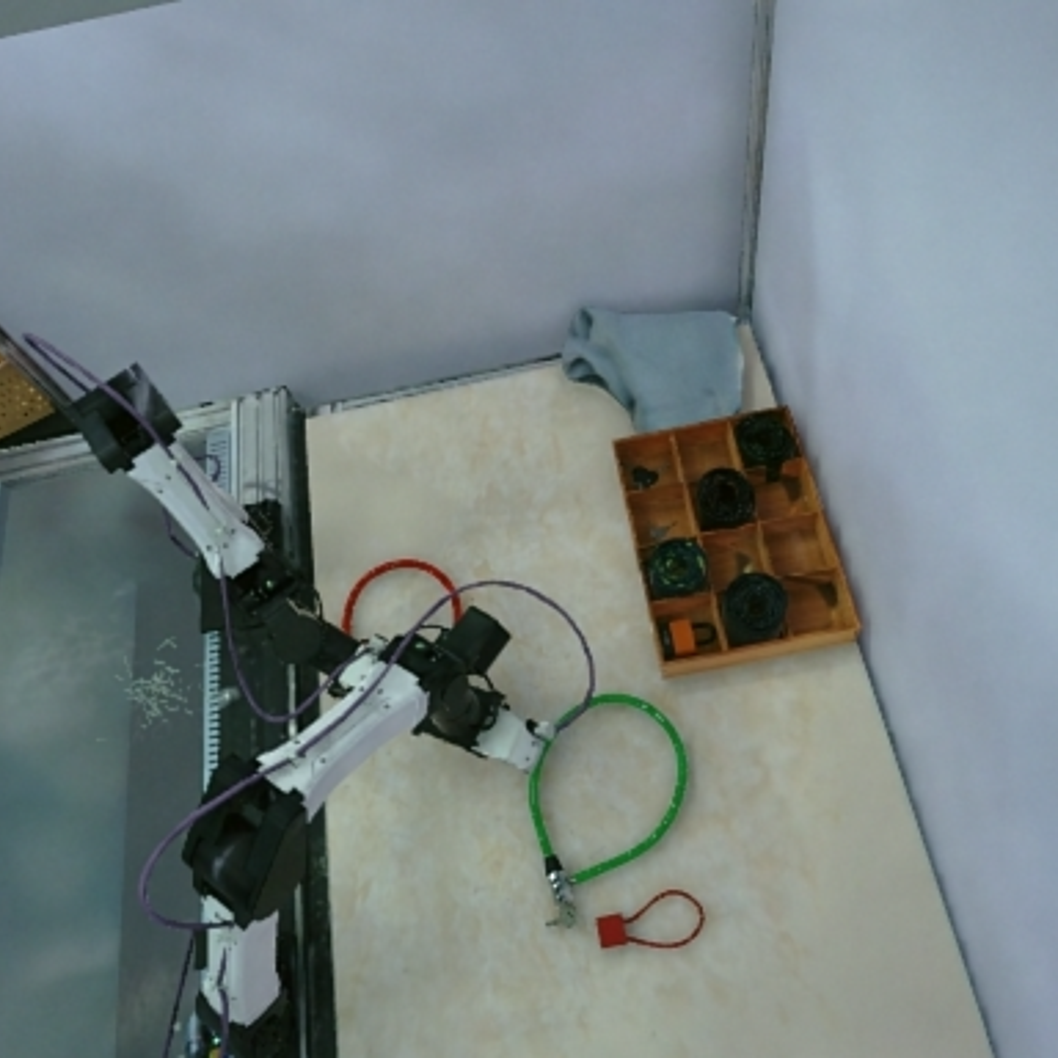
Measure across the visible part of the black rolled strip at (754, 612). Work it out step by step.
Actual size ≈ 9.3 cm
Endpoints: (754, 573), (754, 644)
Size in the image = 644 − 573 = 71 px
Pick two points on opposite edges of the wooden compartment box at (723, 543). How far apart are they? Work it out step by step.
Actual size ≈ 26.3 cm
Endpoints: (636, 562), (826, 521)
Size in the image = √((826 − 636)² + (562 − 521)²) = 194 px
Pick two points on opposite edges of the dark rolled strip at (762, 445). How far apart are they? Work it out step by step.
Actual size ≈ 8.6 cm
Endpoints: (733, 430), (787, 459)
Size in the image = √((787 − 733)² + (459 − 430)²) = 61 px
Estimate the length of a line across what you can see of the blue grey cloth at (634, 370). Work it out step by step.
Actual size ≈ 27.2 cm
Endpoints: (562, 368), (740, 375)
Size in the image = √((740 − 562)² + (375 − 368)²) = 178 px
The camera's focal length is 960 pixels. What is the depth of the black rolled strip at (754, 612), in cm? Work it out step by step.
Distance = focal length × actual size / size in the image = 960 × 9.3 / 71 = 125.7 cm
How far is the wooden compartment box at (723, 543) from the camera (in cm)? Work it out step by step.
Distance = focal length × actual size / size in the image = 960 × 26.3 / 194 = 130.1 cm
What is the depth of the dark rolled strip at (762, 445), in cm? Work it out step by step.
Distance = focal length × actual size / size in the image = 960 × 8.6 / 61 = 135.3 cm
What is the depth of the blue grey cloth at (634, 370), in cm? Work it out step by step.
Distance = focal length × actual size / size in the image = 960 × 27.2 / 178 = 146.7 cm
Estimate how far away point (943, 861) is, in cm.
111.5
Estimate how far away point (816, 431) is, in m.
1.308
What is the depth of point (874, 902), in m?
1.121
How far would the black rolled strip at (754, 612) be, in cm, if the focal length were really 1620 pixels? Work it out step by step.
Distance = focal length × actual size / size in the image = 1620 × 9.3 / 71 = 212.2 cm
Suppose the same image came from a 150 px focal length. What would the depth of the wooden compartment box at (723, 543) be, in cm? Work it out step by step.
Distance = focal length × actual size / size in the image = 150 × 26.3 / 194 = 20.3 cm
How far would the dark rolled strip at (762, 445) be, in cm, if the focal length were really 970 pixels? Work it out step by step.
Distance = focal length × actual size / size in the image = 970 × 8.6 / 61 = 136.8 cm
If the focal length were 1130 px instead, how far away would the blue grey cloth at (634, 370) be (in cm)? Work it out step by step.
Distance = focal length × actual size / size in the image = 1130 × 27.2 / 178 = 172.7 cm
